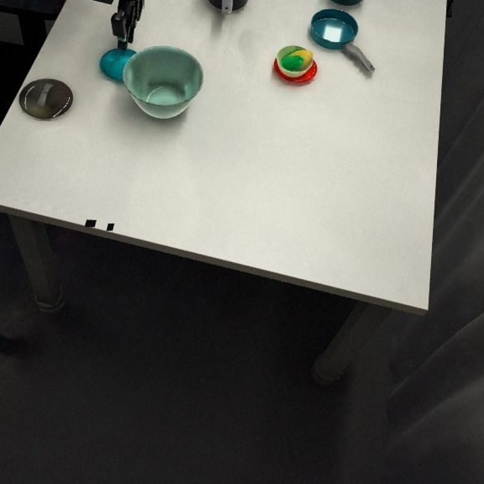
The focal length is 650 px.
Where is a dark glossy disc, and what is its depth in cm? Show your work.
Location: (60, 97)
Endpoints: (19, 101), (72, 95)
Apparent size = √((72 − 19)² + (101 − 95)²) = 53 px
True size ≈ 11.3 cm
Distance = focal length × true size ÷ apparent size = 650 × 11.3 ÷ 53 = 138.6 cm
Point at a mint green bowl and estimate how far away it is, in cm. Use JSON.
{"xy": [153, 81], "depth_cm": 142.3}
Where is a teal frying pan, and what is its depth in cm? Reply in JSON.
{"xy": [328, 29], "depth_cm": 157.1}
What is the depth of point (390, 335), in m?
2.02
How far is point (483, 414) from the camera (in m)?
1.25
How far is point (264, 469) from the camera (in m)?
1.79
